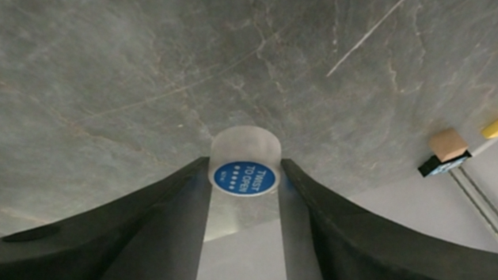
Prompt: How far is the light brown cube at 448,148 beyond where the jaws currently end, along the gripper axis? Reply in plain English.
Response: The approach-axis offset between the TCP and the light brown cube at 448,148 is 12.5 centimetres.

Prompt: How far do the fingertips need to slide left or right to match up with the light brown cube at 448,148? Reply in plain English.
Response: The left/right gap between the gripper fingers and the light brown cube at 448,148 measures 23.7 centimetres right.

